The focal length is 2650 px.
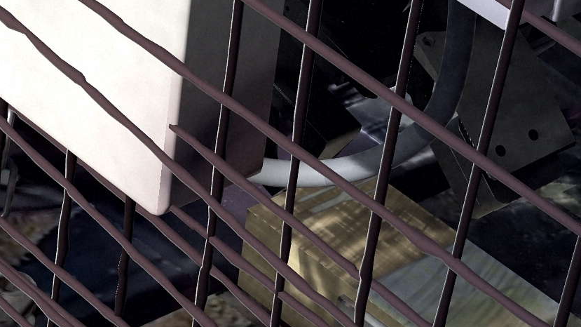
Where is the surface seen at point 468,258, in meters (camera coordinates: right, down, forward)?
(0.080, 0.043, 1.196)

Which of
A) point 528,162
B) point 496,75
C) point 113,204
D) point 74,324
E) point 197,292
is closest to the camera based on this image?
point 496,75

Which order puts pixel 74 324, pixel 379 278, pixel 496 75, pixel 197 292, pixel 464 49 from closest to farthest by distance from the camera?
pixel 496 75, pixel 197 292, pixel 74 324, pixel 464 49, pixel 379 278

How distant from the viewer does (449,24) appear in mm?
785

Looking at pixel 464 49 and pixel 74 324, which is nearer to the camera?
pixel 74 324

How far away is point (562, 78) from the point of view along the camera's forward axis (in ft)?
4.507

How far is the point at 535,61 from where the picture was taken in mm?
1117

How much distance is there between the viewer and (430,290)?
117.3 centimetres

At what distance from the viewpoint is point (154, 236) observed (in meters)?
1.257

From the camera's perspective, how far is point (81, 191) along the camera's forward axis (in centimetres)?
128.0

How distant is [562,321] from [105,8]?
142 mm

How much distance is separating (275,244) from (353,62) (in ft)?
0.457

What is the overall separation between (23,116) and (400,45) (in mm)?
434

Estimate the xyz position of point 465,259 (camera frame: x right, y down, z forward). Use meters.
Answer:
(0.079, 0.043, 1.195)

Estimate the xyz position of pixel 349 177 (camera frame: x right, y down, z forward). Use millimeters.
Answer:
(18, 4, 827)

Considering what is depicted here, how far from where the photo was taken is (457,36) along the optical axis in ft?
2.576

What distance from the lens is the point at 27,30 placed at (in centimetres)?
60.6

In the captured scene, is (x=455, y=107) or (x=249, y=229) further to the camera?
(x=249, y=229)

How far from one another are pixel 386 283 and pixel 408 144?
0.366 metres

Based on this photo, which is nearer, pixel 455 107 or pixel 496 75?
pixel 496 75

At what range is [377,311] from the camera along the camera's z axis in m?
1.161

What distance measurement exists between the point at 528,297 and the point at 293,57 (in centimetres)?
16.3

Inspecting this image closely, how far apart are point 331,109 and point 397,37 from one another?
0.041 m
